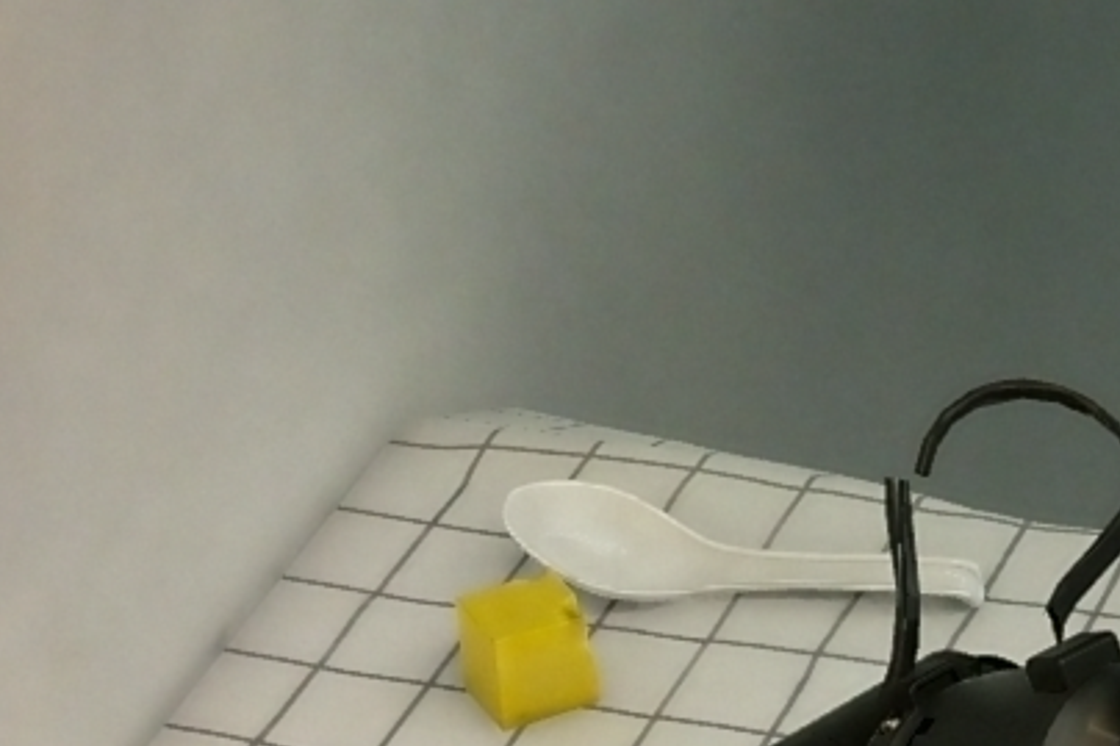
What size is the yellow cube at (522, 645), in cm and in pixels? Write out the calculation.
Real span ≈ 4.6 cm
Endpoints: (504, 585), (544, 718)
Span in the image = √((544 - 504)² + (718 - 585)²) = 139 px
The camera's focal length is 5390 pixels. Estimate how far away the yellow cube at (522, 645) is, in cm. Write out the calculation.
Distance = focal length × real span / span in the image = 5390 × 4.6 / 139 = 178.4 cm
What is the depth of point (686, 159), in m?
2.18
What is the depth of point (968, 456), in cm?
261.5
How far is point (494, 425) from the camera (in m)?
1.94
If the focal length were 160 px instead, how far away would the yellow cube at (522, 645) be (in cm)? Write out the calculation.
Distance = focal length × real span / span in the image = 160 × 4.6 / 139 = 5.3 cm
